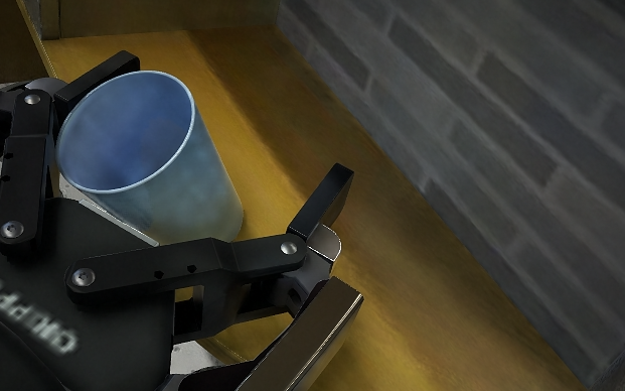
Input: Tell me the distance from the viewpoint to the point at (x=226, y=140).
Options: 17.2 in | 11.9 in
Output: 11.9 in
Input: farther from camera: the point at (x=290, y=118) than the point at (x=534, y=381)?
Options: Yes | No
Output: Yes
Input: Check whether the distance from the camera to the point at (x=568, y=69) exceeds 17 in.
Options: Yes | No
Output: No
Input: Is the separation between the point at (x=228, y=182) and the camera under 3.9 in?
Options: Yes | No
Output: No
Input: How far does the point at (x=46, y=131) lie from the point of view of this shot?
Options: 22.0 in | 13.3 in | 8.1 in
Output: 8.1 in
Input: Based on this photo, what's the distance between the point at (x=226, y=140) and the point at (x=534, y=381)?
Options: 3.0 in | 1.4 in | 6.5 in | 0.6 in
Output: 6.5 in
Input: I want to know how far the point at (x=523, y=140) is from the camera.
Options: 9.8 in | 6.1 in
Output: 9.8 in
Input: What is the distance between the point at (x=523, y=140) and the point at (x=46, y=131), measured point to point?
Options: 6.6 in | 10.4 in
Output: 6.6 in
